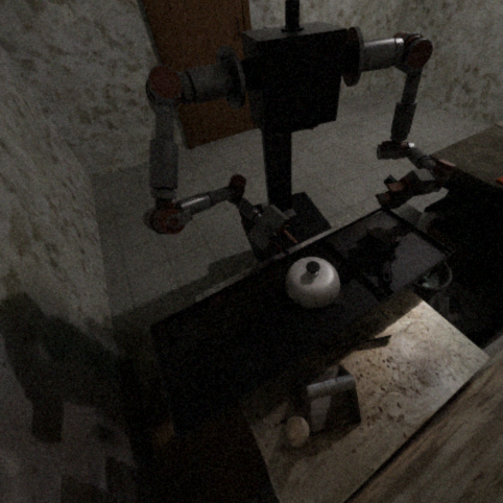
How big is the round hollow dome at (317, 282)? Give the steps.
Actual size ≈ 15.5 cm
Edge pixels: (285, 282), (339, 282)
Apparent size = 339 - 285 = 54 px
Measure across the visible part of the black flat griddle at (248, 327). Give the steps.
Actual size ≈ 88.6 cm
Edge pixels: (163, 386), (404, 220)
Apparent size = sqrt((404 - 163)^2 + (386 - 220)^2) = 293 px
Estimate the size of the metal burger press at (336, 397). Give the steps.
Actual size ≈ 12.4 cm
Edge pixels: (303, 406), (356, 392)
Apparent size = sqrt((356 - 303)^2 + (406 - 392)^2) = 55 px
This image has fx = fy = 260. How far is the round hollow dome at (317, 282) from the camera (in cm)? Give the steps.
Depth = focal length * actual size / apparent size = 260 * 15.5 / 54 = 74.6 cm
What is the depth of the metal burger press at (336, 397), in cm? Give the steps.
Depth = focal length * actual size / apparent size = 260 * 12.4 / 55 = 58.6 cm
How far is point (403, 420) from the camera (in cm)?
58.6
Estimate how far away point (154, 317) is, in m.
1.576
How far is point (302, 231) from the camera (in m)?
1.485
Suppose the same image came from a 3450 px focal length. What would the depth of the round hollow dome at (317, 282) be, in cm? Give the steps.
Depth = focal length * actual size / apparent size = 3450 * 15.5 / 54 = 990.3 cm
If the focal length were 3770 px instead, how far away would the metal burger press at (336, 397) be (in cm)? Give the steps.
Depth = focal length * actual size / apparent size = 3770 * 12.4 / 55 = 850.0 cm
